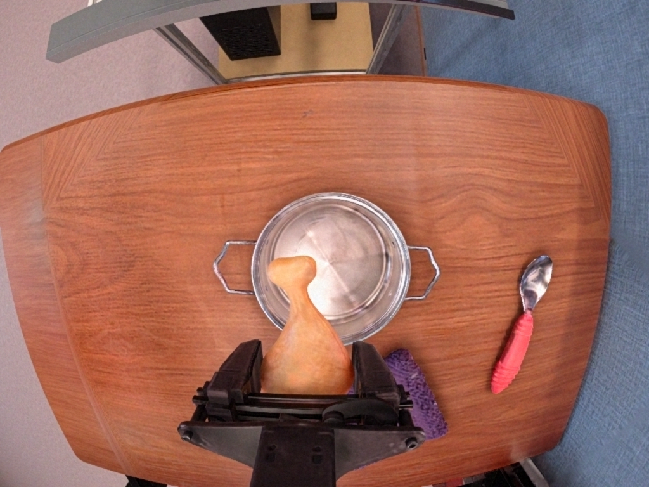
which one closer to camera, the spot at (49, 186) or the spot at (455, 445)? The spot at (49, 186).
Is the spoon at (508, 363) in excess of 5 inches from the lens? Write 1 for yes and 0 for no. 1
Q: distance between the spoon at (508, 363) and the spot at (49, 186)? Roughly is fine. 17 inches.
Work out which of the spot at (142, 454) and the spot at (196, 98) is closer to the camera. The spot at (196, 98).
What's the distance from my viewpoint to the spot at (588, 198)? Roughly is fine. 9 inches.
